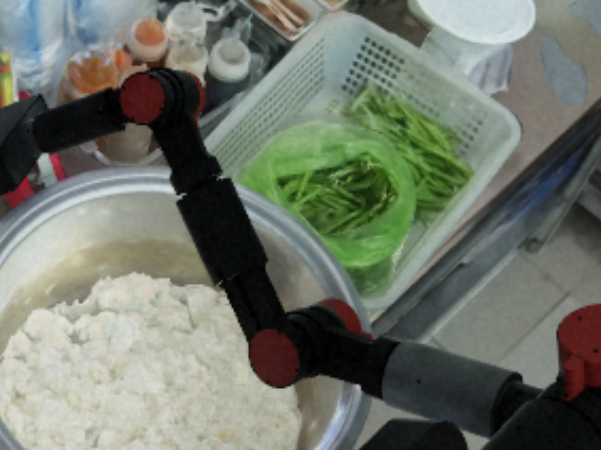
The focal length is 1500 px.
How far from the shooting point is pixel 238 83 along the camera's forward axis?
187.8 cm

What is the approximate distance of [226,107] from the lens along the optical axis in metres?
1.88

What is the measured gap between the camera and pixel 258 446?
1655 millimetres

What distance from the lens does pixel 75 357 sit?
5.557 feet

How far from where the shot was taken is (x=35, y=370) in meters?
1.67

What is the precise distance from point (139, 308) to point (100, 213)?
133 mm

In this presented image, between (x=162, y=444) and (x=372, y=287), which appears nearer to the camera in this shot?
(x=162, y=444)

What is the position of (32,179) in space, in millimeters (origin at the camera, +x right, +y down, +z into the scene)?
(-322, -55, 1798)

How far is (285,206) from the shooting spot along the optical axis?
5.786 ft

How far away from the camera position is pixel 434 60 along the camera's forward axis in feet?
6.51

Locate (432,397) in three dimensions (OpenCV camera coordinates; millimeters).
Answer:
(120, 158, 1383)

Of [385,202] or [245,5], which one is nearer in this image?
[385,202]

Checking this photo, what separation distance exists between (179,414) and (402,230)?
1.158ft

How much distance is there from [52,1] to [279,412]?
1.827 feet

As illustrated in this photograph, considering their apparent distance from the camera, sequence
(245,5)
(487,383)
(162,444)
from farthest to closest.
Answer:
(245,5)
(162,444)
(487,383)

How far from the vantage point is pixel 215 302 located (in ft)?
5.81

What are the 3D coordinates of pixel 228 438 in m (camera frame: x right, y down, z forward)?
(-0.080, 0.236, 1.655)

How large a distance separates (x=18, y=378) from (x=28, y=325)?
8.3 cm

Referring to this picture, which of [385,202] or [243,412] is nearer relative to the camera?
[243,412]

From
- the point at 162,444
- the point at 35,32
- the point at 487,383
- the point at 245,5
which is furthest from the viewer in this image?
the point at 245,5

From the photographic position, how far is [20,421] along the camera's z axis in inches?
64.69

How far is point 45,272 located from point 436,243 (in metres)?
0.47

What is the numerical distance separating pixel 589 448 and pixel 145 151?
33.38 inches
